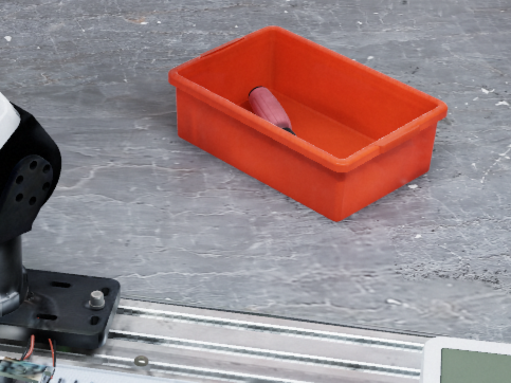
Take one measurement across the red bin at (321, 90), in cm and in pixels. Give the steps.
Physical size ≈ 21.9 cm
Edge pixels: (180, 64), (419, 175)
Size in the image = √((419 - 180)² + (175 - 64)²) = 264 px
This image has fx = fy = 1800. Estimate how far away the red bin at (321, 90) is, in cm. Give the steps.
Depth = focal length × physical size / size in the image = 1800 × 21.9 / 264 = 149.3 cm
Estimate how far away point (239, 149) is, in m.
1.471
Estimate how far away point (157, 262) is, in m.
1.368
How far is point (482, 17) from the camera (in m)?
1.729
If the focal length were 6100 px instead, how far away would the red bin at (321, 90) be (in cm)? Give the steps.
Depth = focal length × physical size / size in the image = 6100 × 21.9 / 264 = 506.0 cm
